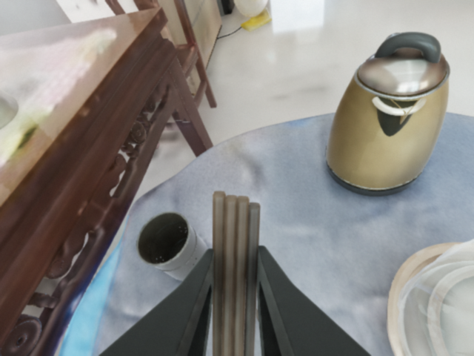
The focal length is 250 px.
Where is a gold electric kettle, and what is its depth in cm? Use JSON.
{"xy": [386, 102], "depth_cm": 29.7}
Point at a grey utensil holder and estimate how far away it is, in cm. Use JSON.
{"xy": [164, 238], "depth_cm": 42.5}
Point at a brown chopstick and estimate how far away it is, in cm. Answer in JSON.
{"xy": [218, 214], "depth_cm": 10.5}
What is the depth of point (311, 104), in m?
1.452
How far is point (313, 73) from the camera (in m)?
1.616
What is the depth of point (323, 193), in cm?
45.3
